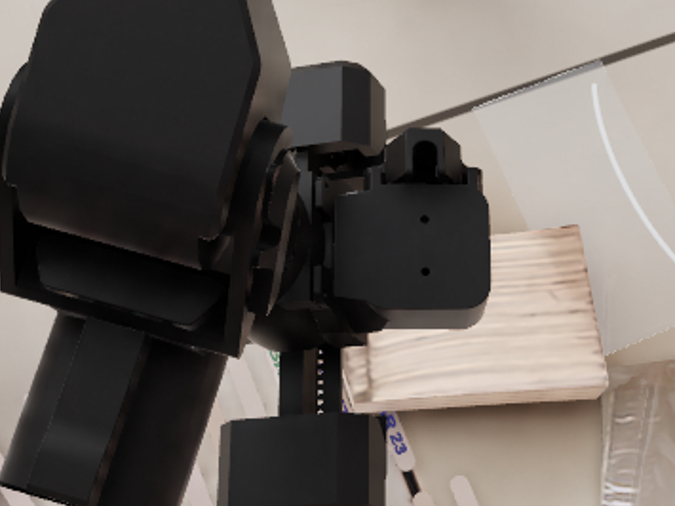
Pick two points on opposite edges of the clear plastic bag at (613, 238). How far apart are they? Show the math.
Physical size ≈ 15.6 cm
Endpoints: (534, 84), (661, 332)
Apparent size = √((661 - 534)² + (332 - 84)²) = 279 px
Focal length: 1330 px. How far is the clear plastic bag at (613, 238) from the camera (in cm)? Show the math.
Distance from the camera = focal length · physical size / apparent size = 1330 · 15.6 / 279 = 74.4 cm
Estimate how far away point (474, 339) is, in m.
0.669
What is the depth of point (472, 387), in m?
0.660
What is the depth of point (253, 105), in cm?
35.8
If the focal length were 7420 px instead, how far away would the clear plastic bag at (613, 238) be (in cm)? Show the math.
Distance from the camera = focal length · physical size / apparent size = 7420 · 15.6 / 279 = 414.9 cm
